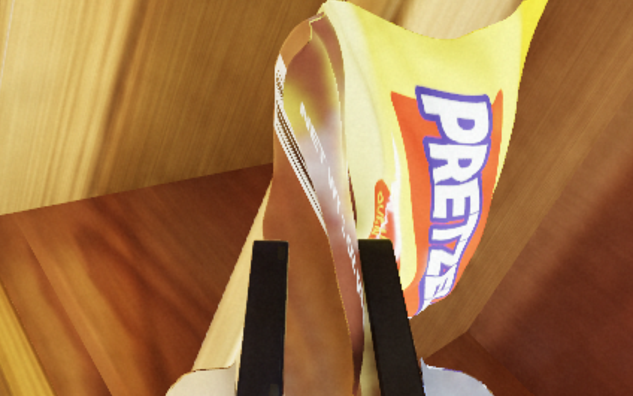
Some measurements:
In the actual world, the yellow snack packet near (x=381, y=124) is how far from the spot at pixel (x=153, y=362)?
43.7 centimeters.
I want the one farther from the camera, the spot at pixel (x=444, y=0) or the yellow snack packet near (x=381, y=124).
The spot at pixel (x=444, y=0).
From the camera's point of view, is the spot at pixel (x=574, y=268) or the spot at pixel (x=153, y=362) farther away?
The spot at pixel (x=574, y=268).
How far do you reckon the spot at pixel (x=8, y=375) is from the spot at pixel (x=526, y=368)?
48.5 centimeters.
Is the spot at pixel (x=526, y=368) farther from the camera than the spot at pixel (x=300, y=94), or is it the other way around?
The spot at pixel (x=526, y=368).
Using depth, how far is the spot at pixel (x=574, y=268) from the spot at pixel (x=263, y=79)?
37.3 centimeters.
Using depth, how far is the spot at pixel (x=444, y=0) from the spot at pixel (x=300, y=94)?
17.2 centimeters.
